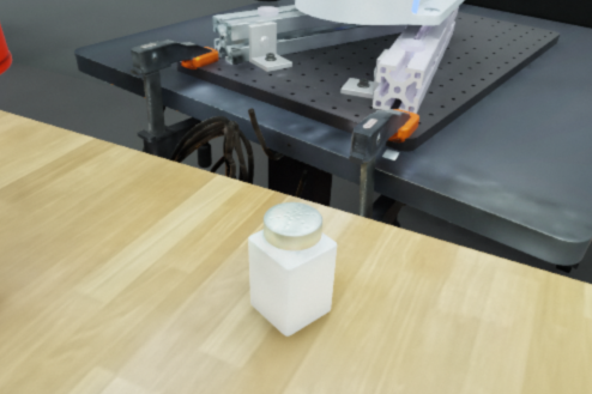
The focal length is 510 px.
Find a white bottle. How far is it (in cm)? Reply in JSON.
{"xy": [278, 278], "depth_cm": 26.3}
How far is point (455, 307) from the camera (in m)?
0.308
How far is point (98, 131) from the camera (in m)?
2.121
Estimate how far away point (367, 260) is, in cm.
34.1
